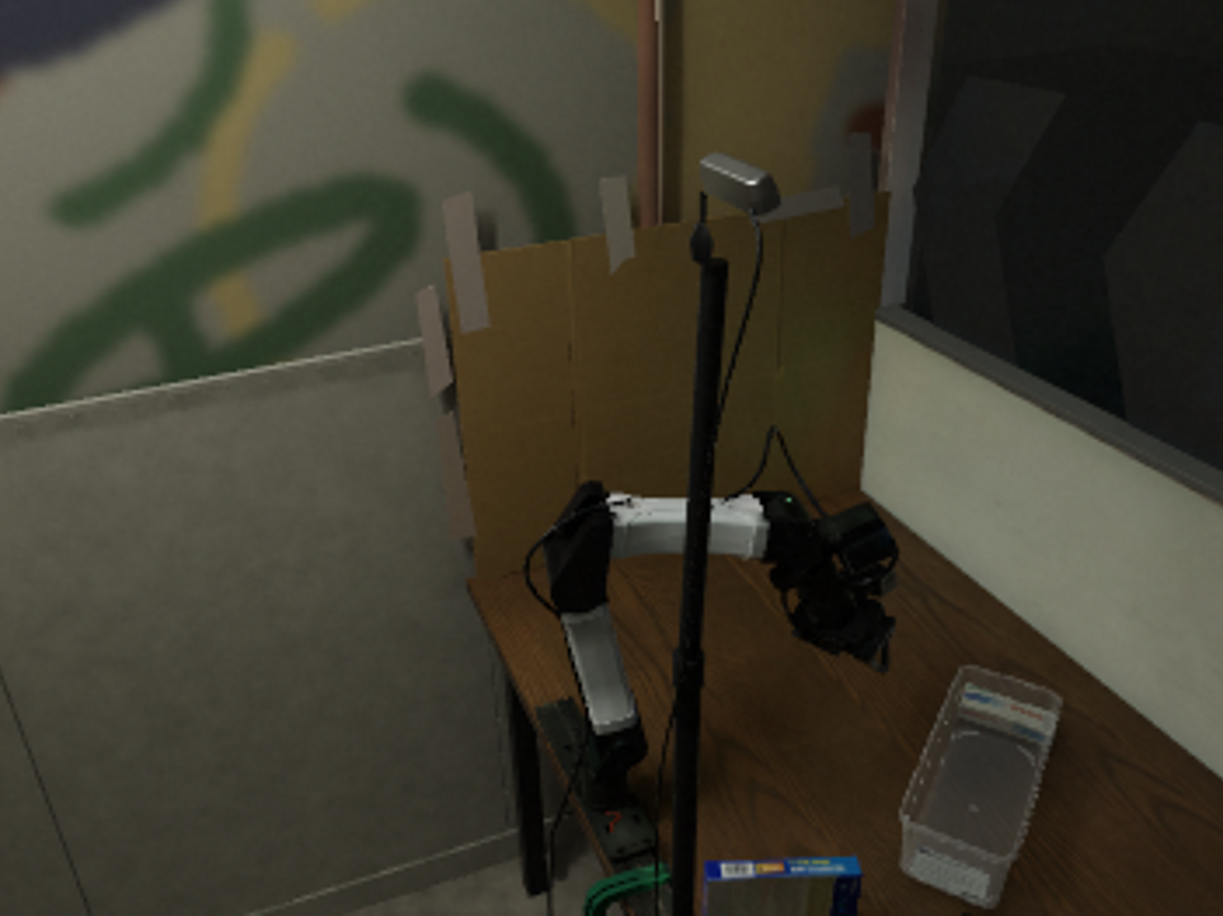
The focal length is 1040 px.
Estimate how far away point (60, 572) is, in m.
1.61
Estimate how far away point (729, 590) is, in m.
1.79
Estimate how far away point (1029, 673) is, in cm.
156.6
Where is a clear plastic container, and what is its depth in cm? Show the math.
Pixel: (945, 820)
Endpoints: (920, 760), (1034, 806)
Size in the image = sqrt((1034 - 920)^2 + (806 - 760)^2) = 123 px
Actual size: about 14.3 cm
Depth = focal length * actual size / size in the image = 1040 * 14.3 / 123 = 120.9 cm
